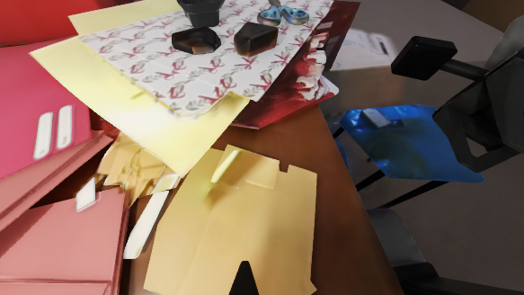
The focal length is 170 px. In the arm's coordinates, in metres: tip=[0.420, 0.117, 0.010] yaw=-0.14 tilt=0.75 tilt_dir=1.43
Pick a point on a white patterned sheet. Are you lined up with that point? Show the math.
White patterned sheet: at (225, 73)
Spot straight below the gripper: (246, 263)
Offset right in the image ≈ -0.018 m
Offset up in the image ≈ 0.134 m
Image right, in the arm's axes = (cos(yaw), sin(yaw)) = (cos(-0.14), sin(-0.14)) = (0.990, -0.140)
Image up, in the arm's axes = (-sin(yaw), cos(yaw)) = (0.140, 0.990)
Move = offset right · image right + offset up · image up = -0.018 · (0.990, -0.140) + 0.134 · (0.140, 0.990) = (0.001, 0.135) m
Goal = tip + move = (0.420, 0.117) + (0.001, 0.135) = (0.421, 0.252) m
Length of the move = √(0.001² + 0.135²) = 0.135 m
Lined up (within 0.02 m)? 0.135 ≥ 0.02, so no
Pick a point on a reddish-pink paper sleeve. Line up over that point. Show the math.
Reddish-pink paper sleeve: at (90, 245)
Spot straight below the gripper: (246, 263)
Offset right in the image ≈ -0.121 m
Offset up in the image ≈ 0.012 m
Image right, in the arm's axes = (cos(yaw), sin(yaw)) = (cos(-0.14), sin(-0.14)) = (0.990, -0.140)
Image up, in the arm's axes = (-sin(yaw), cos(yaw)) = (0.140, 0.990)
Move = offset right · image right + offset up · image up = -0.121 · (0.990, -0.140) + 0.012 · (0.140, 0.990) = (-0.118, 0.029) m
Goal = tip + move = (0.420, 0.117) + (-0.118, 0.029) = (0.302, 0.146) m
Length of the move = √((-0.118)² + 0.029²) = 0.122 m
Lined up already (within 0.02 m)? 0.122 ≥ 0.02, so no
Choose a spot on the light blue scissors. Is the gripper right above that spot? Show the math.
Light blue scissors: at (287, 13)
Spot straight below the gripper: (246, 263)
Offset right in the image ≈ 0.052 m
Offset up in the image ≈ 0.255 m
Image right, in the arm's axes = (cos(yaw), sin(yaw)) = (cos(-0.14), sin(-0.14)) = (0.990, -0.140)
Image up, in the arm's axes = (-sin(yaw), cos(yaw)) = (0.140, 0.990)
Move = offset right · image right + offset up · image up = 0.052 · (0.990, -0.140) + 0.255 · (0.140, 0.990) = (0.087, 0.245) m
Goal = tip + move = (0.420, 0.117) + (0.087, 0.245) = (0.507, 0.362) m
Length of the move = √(0.087² + 0.245²) = 0.260 m
Lined up (within 0.02 m)? 0.260 ≥ 0.02, so no
